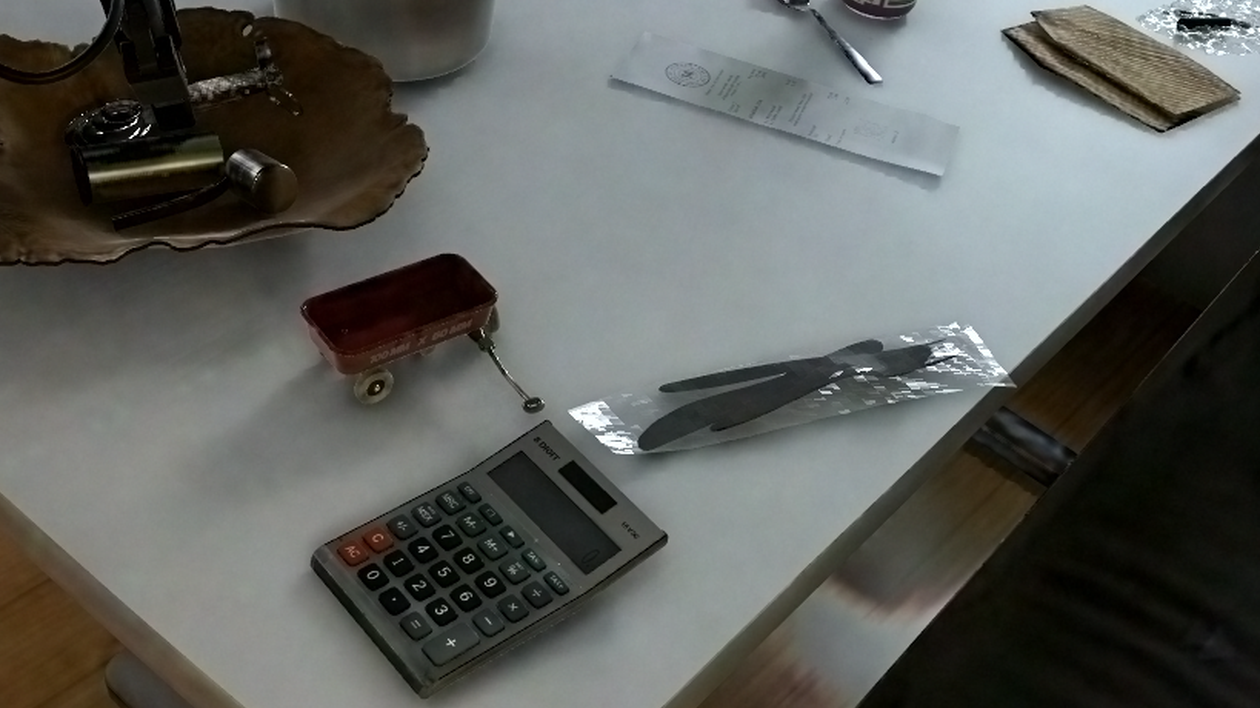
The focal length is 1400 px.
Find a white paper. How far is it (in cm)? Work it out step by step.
Pixel: (714, 76)
Edges: (626, 55), (950, 151)
Size in pixels = √((950 - 626)² + (151 - 55)²) = 338 px
True size ≈ 24.7 cm
Depth = focal length × true size / size in pixels = 1400 × 24.7 / 338 = 102.3 cm
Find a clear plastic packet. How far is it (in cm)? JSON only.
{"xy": [923, 367], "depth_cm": 80.8}
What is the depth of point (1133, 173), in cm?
101.8
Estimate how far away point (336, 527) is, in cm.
69.0
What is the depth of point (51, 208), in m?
0.80
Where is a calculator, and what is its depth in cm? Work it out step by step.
Pixel: (568, 536)
Edges: (361, 629), (613, 483)
Size in pixels = √((613 - 361)² + (629 - 483)²) = 291 px
True size ≈ 14.5 cm
Depth = focal length × true size / size in pixels = 1400 × 14.5 / 291 = 69.8 cm
